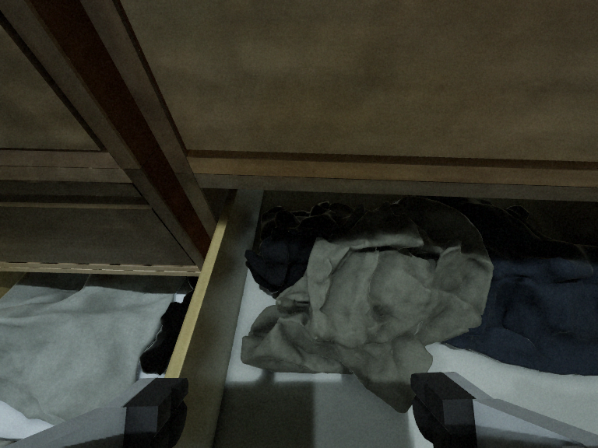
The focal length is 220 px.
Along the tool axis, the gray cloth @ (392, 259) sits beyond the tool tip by 0.193m.
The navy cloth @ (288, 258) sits 0.202m from the gripper's fingertips.
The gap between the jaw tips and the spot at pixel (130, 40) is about 0.220m.
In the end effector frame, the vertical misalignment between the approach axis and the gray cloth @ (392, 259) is 0.044m up.
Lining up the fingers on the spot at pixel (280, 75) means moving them 0.012m left and 0.175m up.
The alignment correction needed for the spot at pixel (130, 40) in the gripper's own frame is 0.109m left and 0.187m up.
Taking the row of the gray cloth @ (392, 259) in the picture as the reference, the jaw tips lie below it.
